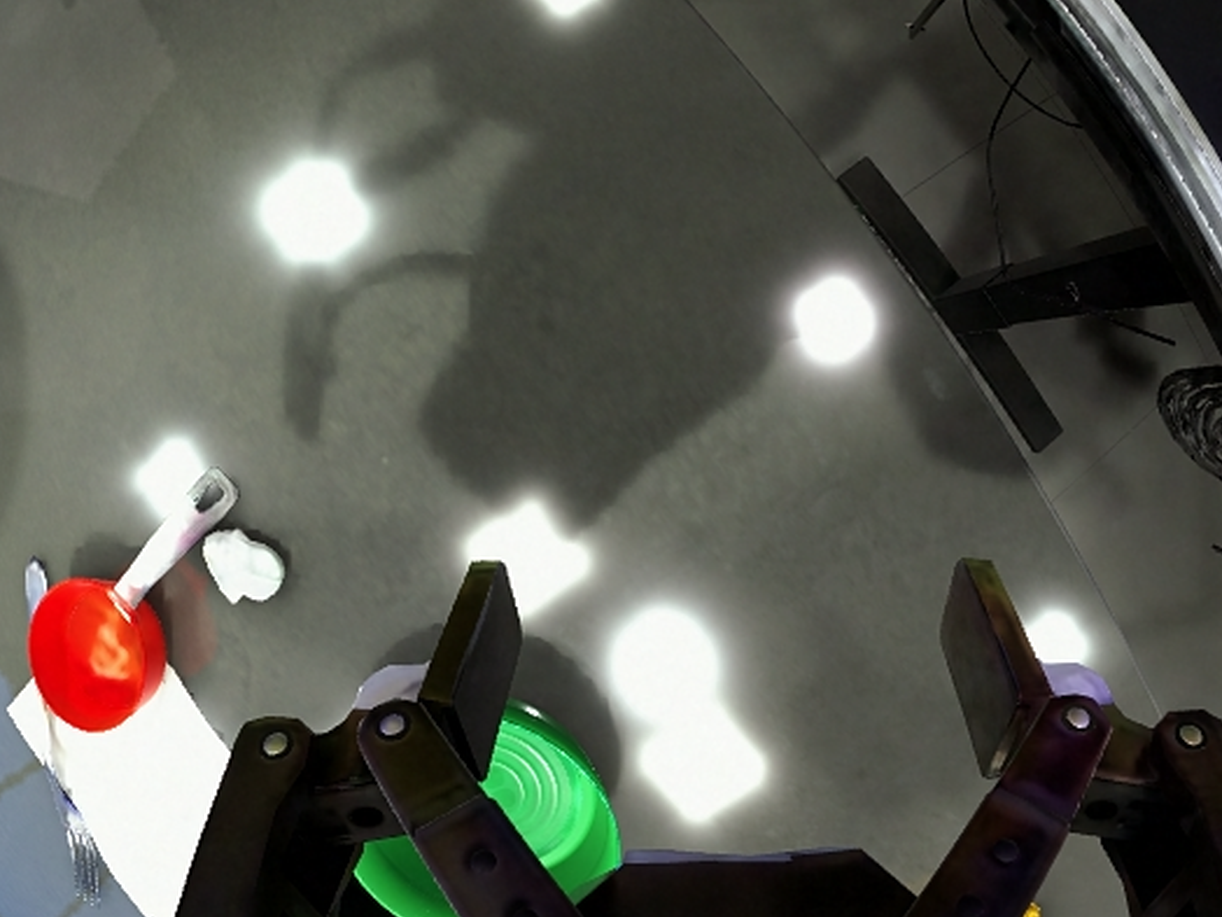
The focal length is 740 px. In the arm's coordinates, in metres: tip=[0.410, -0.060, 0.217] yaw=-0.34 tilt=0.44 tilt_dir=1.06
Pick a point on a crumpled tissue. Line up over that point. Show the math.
Crumpled tissue: pixel (227, 556)
Going straight down, the gripper lands at: (695, 472)
Offset right in the picture ≈ -0.202 m
Offset up in the picture ≈ -0.032 m
Picture right, in the arm's axes = (cos(yaw), sin(yaw)) = (cos(-0.34), sin(-0.34)) = (0.943, -0.333)
Picture up, in the arm's axes = (-sin(yaw), cos(yaw)) = (0.333, 0.943)
Move = offset right × picture right + offset up × picture up = -0.202 × (0.943, -0.333) + (-0.032) × (0.333, 0.943) = (-0.201, 0.037) m
New position = tip + move = (0.410, -0.060) + (-0.201, 0.037) = (0.209, -0.023) m
Length of the move = √((-0.201)² + 0.037²) = 0.204 m
Lined up before moving (within 0.02 m)? 0.204 ≥ 0.02, so no
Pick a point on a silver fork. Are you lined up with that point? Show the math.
Silver fork: pixel (78, 822)
Going straight down, the gripper lands at: (695, 472)
Offset right in the picture ≈ -0.370 m
Offset up in the picture ≈ -0.203 m
Picture right, in the arm's axes = (cos(yaw), sin(yaw)) = (cos(-0.34), sin(-0.34)) = (0.943, -0.333)
Picture up, in the arm's axes = (-sin(yaw), cos(yaw)) = (0.333, 0.943)
Move = offset right × picture right + offset up × picture up = -0.370 × (0.943, -0.333) + (-0.203) × (0.333, 0.943) = (-0.417, -0.068) m
New position = tip + move = (0.410, -0.060) + (-0.417, -0.068) = (-0.007, -0.128) m
Length of the move = √((-0.417)² + (-0.068)²) = 0.423 m
Lined up (within 0.02 m)? 0.423 ≥ 0.02, so no
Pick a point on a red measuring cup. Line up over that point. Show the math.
Red measuring cup: pixel (78, 661)
Going straight down, the gripper lands at: (695, 472)
Offset right in the picture ≈ -0.309 m
Offset up in the picture ≈ -0.088 m
Picture right, in the arm's axes = (cos(yaw), sin(yaw)) = (cos(-0.34), sin(-0.34)) = (0.943, -0.333)
Picture up, in the arm's axes = (-sin(yaw), cos(yaw)) = (0.333, 0.943)
Move = offset right × picture right + offset up × picture up = -0.309 × (0.943, -0.333) + (-0.088) × (0.333, 0.943) = (-0.321, 0.020) m
New position = tip + move = (0.410, -0.060) + (-0.321, 0.020) = (0.089, -0.040) m
Length of the move = √((-0.321)² + 0.020²) = 0.322 m
Lined up before moving (within 0.02 m)? 0.322 ≥ 0.02, so no
